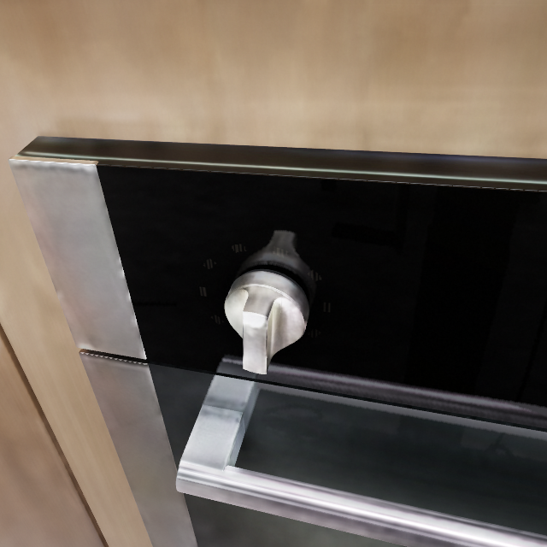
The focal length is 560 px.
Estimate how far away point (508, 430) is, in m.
0.259
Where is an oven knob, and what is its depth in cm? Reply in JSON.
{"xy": [281, 304], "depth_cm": 23.2}
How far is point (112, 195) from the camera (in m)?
0.243
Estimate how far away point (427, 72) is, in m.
0.197
